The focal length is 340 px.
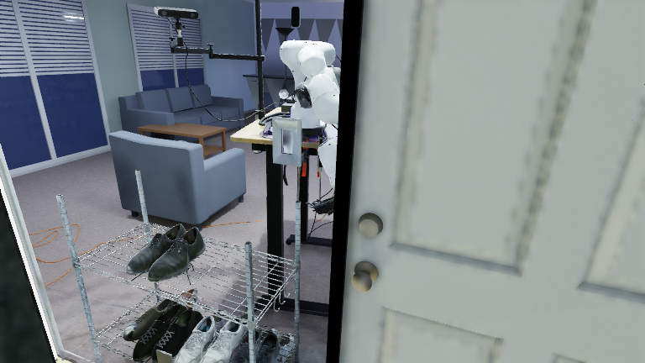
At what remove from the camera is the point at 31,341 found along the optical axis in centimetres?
139.6

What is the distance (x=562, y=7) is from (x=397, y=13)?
0.921ft

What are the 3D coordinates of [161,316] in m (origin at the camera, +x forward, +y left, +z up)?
(1.680, 0.789, -0.661)

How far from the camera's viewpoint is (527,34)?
2.031 feet

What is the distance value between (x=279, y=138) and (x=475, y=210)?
1.646 ft

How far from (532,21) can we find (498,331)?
68.3 cm

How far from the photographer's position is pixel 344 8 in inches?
26.48

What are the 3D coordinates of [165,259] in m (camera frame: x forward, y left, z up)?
(1.395, 0.638, -0.316)

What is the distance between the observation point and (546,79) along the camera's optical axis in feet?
2.071

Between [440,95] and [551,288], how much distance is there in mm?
486

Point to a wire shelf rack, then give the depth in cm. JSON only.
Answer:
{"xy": [252, 337], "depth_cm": 121.5}

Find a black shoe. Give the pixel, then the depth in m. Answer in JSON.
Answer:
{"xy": [175, 255], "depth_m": 1.428}

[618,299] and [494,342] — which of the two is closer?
[618,299]

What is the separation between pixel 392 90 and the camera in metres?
0.733

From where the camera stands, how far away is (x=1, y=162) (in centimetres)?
133.7

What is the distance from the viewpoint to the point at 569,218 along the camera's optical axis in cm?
69.0

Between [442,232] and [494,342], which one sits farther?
[494,342]

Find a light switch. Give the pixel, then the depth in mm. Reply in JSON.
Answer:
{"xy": [292, 140], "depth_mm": 880}

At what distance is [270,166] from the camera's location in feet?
5.631

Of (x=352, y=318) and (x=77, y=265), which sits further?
(x=77, y=265)
